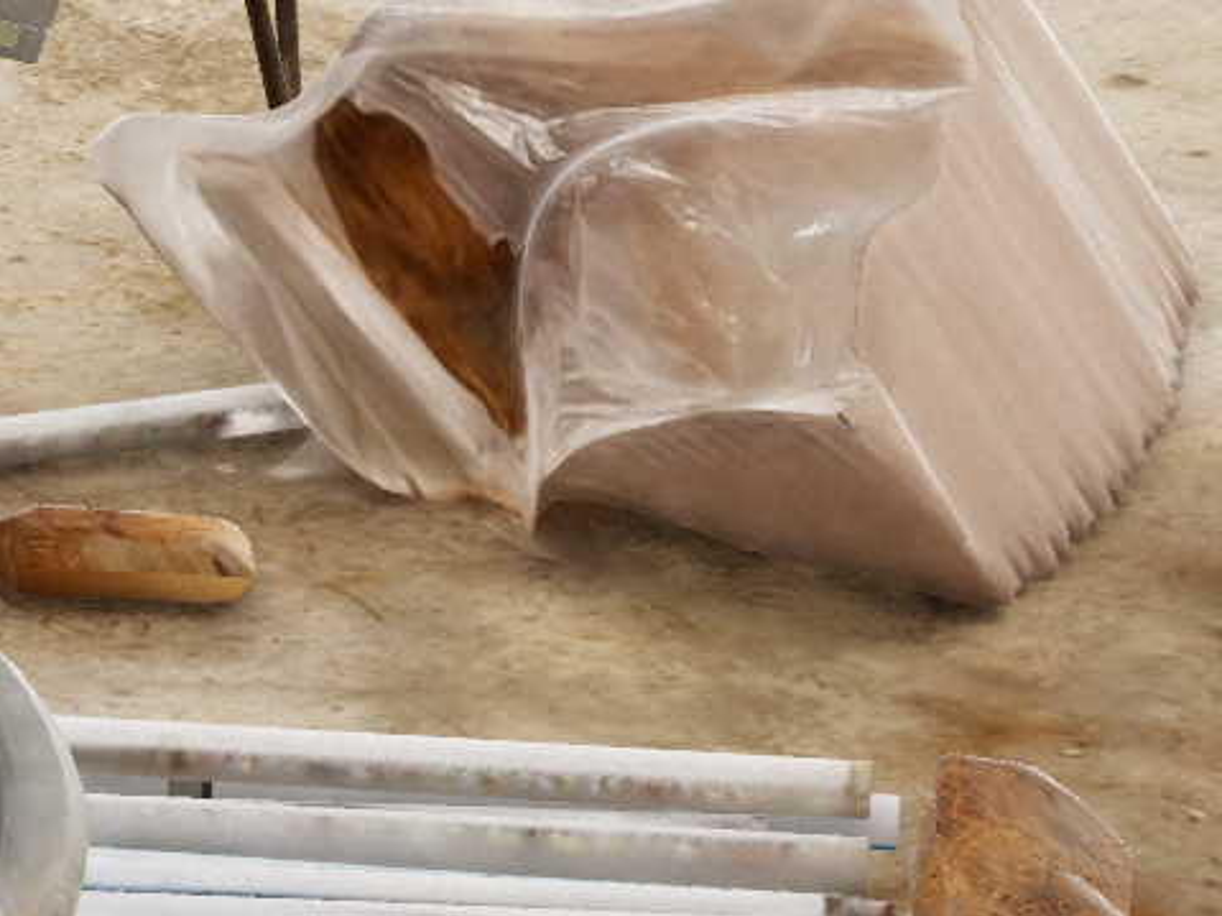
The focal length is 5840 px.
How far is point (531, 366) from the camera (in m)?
1.88
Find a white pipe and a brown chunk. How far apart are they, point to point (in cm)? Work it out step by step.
White pipe: pixel (39, 437), depth ≈ 194.5 cm
Brown chunk: pixel (57, 539), depth ≈ 184.8 cm
Difference in the image plane ≈ 3.5 cm
Depth difference = 194.5 - 184.8 = 9.7 cm
Total distance = √(difference in the image plane² + depth difference²) = √(3.5² + 9.7²) = 10.3 cm
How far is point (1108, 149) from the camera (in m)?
2.08
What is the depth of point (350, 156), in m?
1.95
